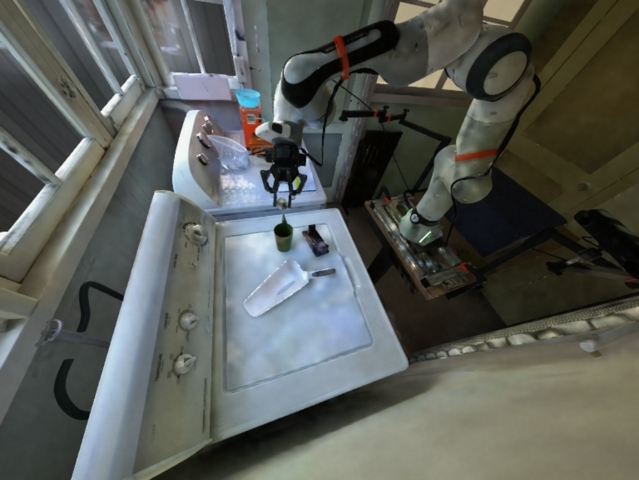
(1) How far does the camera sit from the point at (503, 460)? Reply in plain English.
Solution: Looks like 8.4 inches.
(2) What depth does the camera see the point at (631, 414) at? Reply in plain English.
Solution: Looks like 8.6 inches.
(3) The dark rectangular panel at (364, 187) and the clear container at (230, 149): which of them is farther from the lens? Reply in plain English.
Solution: The dark rectangular panel is further.
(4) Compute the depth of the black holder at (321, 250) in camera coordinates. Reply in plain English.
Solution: Approximately 29.4 inches.
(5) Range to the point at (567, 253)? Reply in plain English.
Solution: Estimated at 49.0 inches.
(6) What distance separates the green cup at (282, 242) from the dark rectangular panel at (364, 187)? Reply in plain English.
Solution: Around 64.1 inches.
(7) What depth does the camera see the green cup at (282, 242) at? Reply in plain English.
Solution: Around 27.5 inches.
